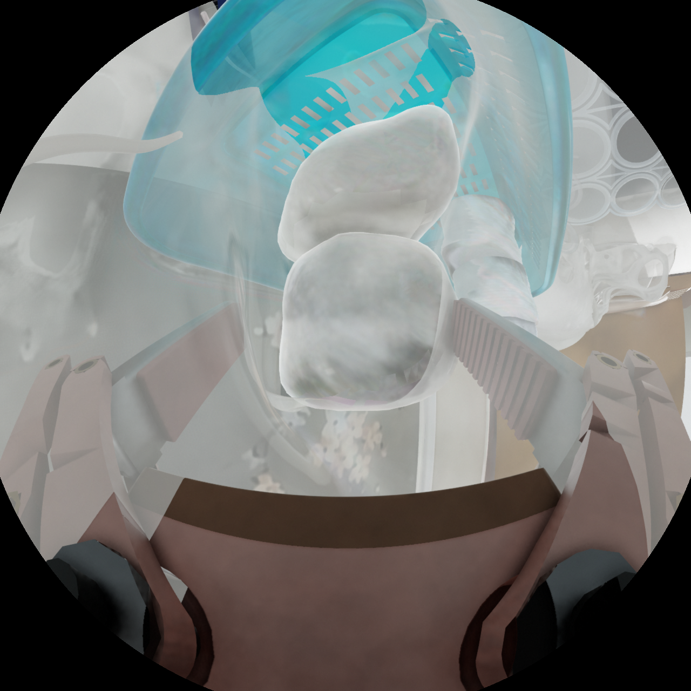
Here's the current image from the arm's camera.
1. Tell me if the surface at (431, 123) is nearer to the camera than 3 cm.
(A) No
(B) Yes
A
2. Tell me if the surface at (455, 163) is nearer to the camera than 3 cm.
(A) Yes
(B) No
B
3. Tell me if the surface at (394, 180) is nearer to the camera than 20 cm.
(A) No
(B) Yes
B
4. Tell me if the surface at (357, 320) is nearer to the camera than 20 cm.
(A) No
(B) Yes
B
